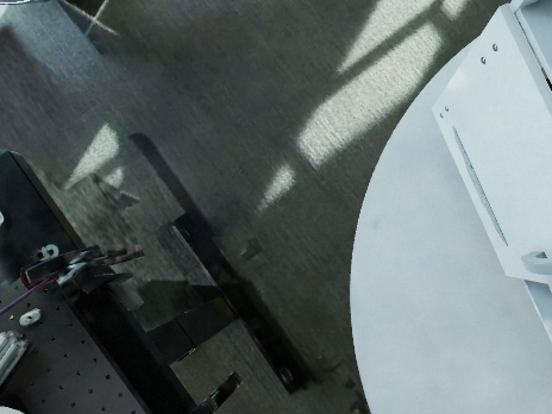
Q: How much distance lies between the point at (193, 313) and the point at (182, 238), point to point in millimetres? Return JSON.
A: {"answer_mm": 359}
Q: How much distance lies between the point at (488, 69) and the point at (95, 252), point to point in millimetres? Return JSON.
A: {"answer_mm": 471}
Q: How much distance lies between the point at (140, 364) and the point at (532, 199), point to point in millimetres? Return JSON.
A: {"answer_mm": 479}
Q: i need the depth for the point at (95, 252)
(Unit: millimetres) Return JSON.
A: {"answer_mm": 578}
